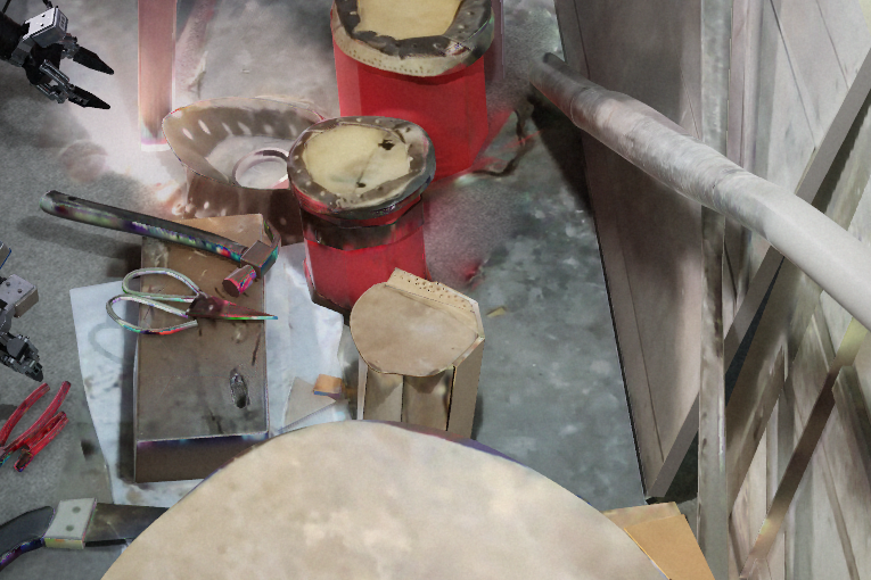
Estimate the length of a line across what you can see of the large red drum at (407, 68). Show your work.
Actual size ≈ 21.5 cm
Endpoints: (335, 68), (483, 68)
Apparent size = 483 − 335 = 148 px
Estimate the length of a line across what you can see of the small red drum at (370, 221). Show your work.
Actual size ≈ 16.7 cm
Endpoints: (301, 221), (424, 221)
Apparent size = 424 − 301 = 123 px
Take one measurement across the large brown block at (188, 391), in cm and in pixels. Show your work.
Actual size ≈ 17.5 cm
Endpoints: (133, 393), (268, 390)
Apparent size = √((268 − 133)² + (393 − 390)²) = 135 px
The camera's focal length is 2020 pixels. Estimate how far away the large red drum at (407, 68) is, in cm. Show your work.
Distance from the camera = focal length × actual size ÷ apparent size = 2020 × 21.5 ÷ 148 = 293.4 cm
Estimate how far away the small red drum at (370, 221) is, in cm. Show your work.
Distance from the camera = focal length × actual size ÷ apparent size = 2020 × 16.7 ÷ 123 = 274.3 cm
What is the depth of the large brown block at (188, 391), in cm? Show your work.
Distance from the camera = focal length × actual size ÷ apparent size = 2020 × 17.5 ÷ 135 = 261.9 cm
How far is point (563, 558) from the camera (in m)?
1.848
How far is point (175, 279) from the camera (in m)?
2.755
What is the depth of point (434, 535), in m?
1.870
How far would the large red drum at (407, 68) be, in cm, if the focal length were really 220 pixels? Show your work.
Distance from the camera = focal length × actual size ÷ apparent size = 220 × 21.5 ÷ 148 = 32.0 cm
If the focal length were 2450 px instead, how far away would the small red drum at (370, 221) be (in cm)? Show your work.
Distance from the camera = focal length × actual size ÷ apparent size = 2450 × 16.7 ÷ 123 = 332.6 cm
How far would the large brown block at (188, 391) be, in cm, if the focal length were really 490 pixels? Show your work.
Distance from the camera = focal length × actual size ÷ apparent size = 490 × 17.5 ÷ 135 = 63.5 cm
